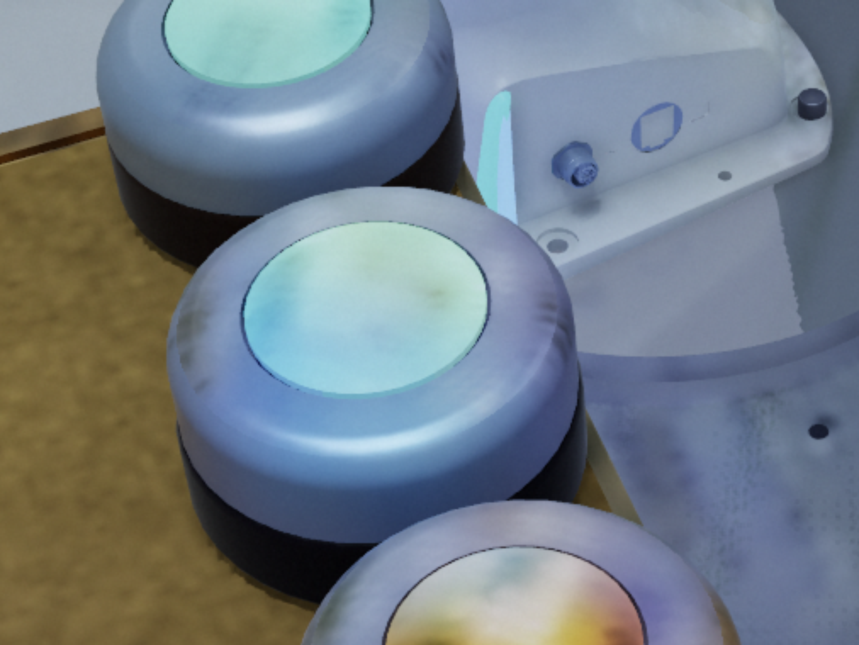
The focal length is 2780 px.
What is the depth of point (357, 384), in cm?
46.5
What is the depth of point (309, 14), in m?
0.532
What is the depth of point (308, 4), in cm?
53.4
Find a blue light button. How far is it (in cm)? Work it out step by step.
Pixel: (338, 467)
Edges: (180, 453), (570, 298)
Size in pixels = √((570 − 180)² + (453 − 298)²) = 420 px
True size ≈ 7.3 cm
Depth = focal length × true size / size in pixels = 2780 × 7.3 / 420 = 48.3 cm
